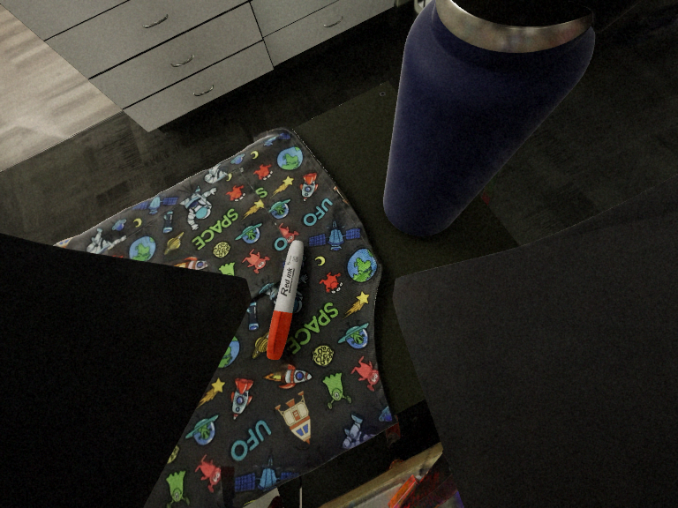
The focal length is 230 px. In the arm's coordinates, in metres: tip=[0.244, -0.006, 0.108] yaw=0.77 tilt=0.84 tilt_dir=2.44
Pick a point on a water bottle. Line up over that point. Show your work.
Water bottle: at (453, 96)
Spot straight below the gripper: (350, 306)
Error right in the image ≈ 0.063 m
Error up in the image ≈ 0.091 m
Image right, in the arm's axes = (cos(yaw), sin(yaw)) = (cos(0.77), sin(0.77)) = (0.718, 0.696)
Image up, in the arm's axes = (-sin(yaw), cos(yaw)) = (-0.696, 0.718)
Move = error right * image right + error up * image up = 0.063 * (0.718, 0.696) + 0.091 * (-0.696, 0.718) = (-0.018, 0.109) m
Goal = tip + move = (0.244, -0.006) + (-0.018, 0.109) = (0.226, 0.103) m
Length of the move = sqrt((-0.018)^2 + 0.109^2) = 0.110 m
Lined up to begin with (within 0.02 m)? 0.110 >= 0.02, so no
